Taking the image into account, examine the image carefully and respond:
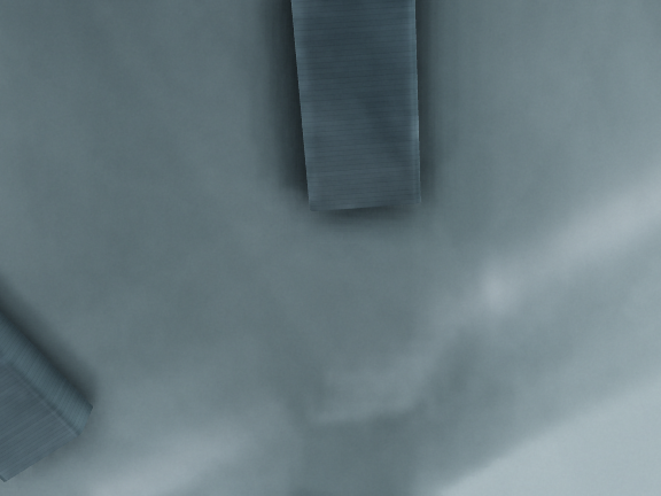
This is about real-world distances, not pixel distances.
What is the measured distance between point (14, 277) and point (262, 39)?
4.2 cm

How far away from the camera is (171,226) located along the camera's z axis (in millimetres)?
92

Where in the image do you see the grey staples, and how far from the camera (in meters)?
(339, 137), 0.083 meters

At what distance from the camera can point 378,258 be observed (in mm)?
95

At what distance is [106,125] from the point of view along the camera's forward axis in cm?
8.7

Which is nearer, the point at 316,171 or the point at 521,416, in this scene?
the point at 316,171

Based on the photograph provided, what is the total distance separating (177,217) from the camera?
92mm

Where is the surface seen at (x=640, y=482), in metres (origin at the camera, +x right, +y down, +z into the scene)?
(0.047, 0.036, 0.112)

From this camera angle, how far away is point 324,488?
0.356ft

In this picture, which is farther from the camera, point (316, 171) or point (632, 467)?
point (632, 467)

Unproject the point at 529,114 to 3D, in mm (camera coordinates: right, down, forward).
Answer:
(24, -16, 89)

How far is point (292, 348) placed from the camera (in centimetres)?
9.9

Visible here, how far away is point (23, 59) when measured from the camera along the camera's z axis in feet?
0.28

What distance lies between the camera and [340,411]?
0.10 m

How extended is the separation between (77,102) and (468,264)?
0.05 metres

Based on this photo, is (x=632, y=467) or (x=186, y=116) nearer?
(x=186, y=116)
